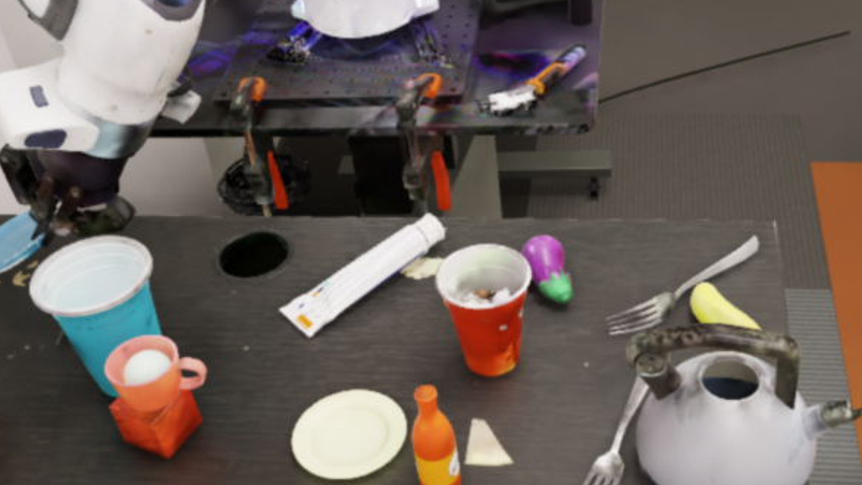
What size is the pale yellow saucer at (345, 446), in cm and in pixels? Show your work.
True span ≈ 9.7 cm
Edge pixels: (293, 453), (405, 416)
Span in pixels = √((405 - 293)² + (453 - 416)²) = 118 px
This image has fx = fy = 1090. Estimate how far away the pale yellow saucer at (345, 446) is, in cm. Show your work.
Distance from the camera = focal length × true span / span in pixels = 1090 × 9.7 / 118 = 89.6 cm
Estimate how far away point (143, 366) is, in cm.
88.3
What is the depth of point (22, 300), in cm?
109.1
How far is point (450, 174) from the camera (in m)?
1.55
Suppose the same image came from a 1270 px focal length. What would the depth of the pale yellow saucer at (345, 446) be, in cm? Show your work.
Distance from the camera = focal length × true span / span in pixels = 1270 × 9.7 / 118 = 104.4 cm
